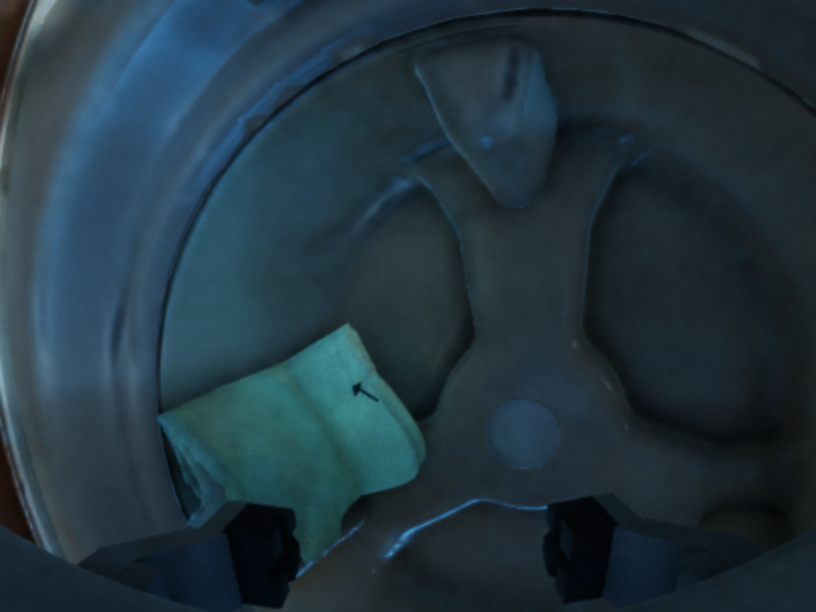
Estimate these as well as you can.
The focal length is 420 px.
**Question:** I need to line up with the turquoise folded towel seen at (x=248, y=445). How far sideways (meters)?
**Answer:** 0.058 to the left

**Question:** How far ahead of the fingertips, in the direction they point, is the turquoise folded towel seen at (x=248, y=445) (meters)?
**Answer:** 0.047

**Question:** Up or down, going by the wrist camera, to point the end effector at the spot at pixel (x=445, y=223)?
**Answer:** up

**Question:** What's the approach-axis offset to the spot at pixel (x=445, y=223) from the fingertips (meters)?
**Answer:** 0.089

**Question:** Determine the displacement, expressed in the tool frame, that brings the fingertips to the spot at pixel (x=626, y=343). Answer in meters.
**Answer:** 0.080 to the right, 0.035 up, 0.065 forward

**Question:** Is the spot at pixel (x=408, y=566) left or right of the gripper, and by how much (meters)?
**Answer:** 0.006 to the left

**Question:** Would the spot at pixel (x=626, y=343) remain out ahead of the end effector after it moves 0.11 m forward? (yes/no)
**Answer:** no

